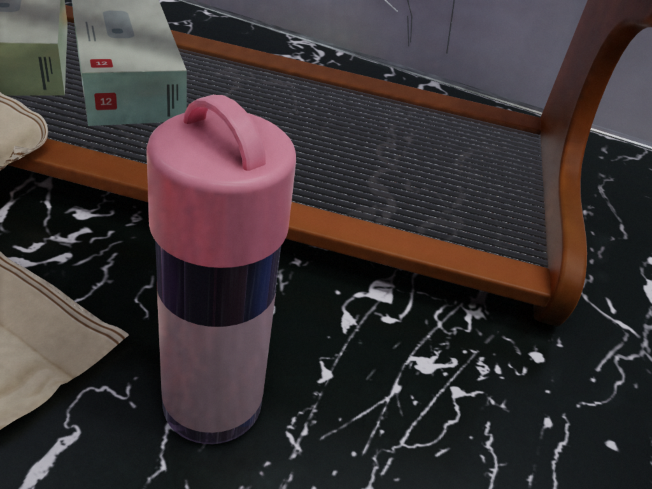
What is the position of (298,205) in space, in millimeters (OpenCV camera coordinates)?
(-14, -19, 319)

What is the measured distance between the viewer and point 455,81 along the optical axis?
0.54 m

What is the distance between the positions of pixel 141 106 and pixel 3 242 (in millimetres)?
105

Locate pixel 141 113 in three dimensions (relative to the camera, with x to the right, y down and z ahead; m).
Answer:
(-0.105, -0.075, 0.358)

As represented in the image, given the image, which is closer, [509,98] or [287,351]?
[287,351]

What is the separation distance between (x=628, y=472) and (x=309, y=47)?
403 millimetres

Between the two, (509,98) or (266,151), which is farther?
(509,98)

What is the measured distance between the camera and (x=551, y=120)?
399mm

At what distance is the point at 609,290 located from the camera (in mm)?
344

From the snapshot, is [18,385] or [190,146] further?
[18,385]

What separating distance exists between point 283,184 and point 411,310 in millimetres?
156

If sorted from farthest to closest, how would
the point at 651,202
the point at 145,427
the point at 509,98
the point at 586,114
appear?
the point at 509,98 > the point at 651,202 > the point at 586,114 > the point at 145,427

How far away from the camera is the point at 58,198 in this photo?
0.34 m

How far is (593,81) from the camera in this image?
33.7 centimetres

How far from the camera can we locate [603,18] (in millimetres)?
336

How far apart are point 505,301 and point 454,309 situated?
0.03 m

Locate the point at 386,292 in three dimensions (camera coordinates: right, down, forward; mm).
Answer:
(30, 24, 317)

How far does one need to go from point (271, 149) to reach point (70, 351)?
0.14 meters

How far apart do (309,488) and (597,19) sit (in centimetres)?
28.8

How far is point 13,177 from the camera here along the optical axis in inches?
13.62

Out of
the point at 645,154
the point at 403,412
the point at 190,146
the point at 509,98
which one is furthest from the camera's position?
the point at 509,98

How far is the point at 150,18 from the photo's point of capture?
0.40 metres

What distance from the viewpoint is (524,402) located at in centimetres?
27.6
